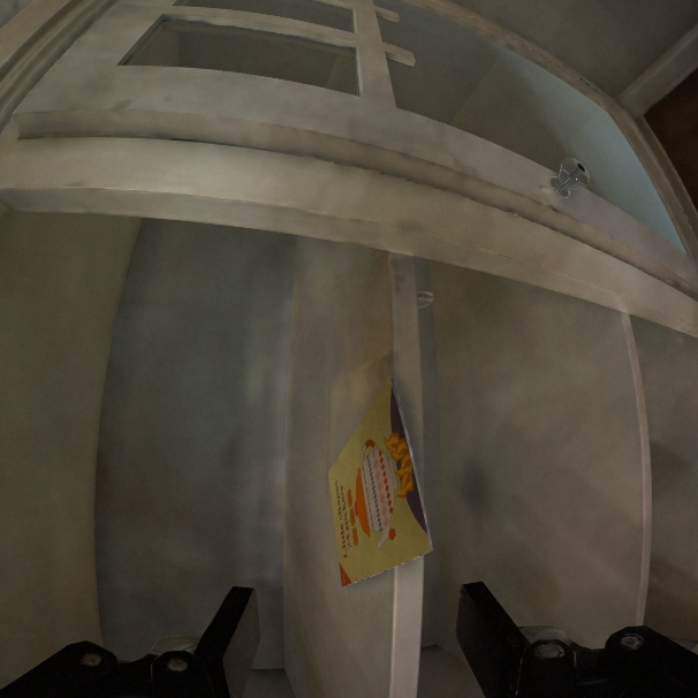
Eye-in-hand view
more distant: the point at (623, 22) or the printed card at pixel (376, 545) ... the point at (623, 22)
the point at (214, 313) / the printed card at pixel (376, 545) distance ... 49.5 cm
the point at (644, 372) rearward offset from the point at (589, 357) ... 15.5 cm
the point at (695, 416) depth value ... 42.6 cm
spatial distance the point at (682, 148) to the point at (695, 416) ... 54.3 cm
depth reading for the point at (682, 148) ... 49.0 cm
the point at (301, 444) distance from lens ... 46.7 cm
